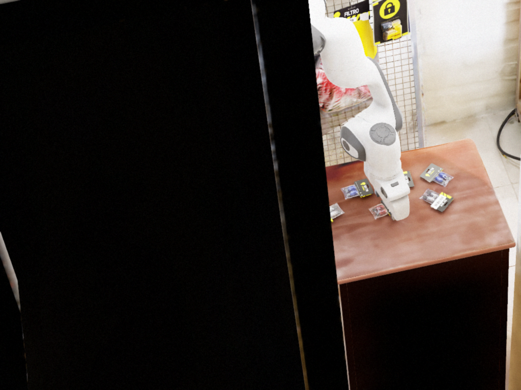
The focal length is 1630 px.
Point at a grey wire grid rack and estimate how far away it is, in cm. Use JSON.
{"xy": [417, 87], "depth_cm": 532.2}
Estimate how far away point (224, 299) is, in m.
4.15
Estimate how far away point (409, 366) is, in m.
4.66
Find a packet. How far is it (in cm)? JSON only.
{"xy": [433, 171], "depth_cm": 448.3}
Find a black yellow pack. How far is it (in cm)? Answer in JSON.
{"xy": [391, 18], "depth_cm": 509.0}
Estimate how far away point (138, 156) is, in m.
3.69
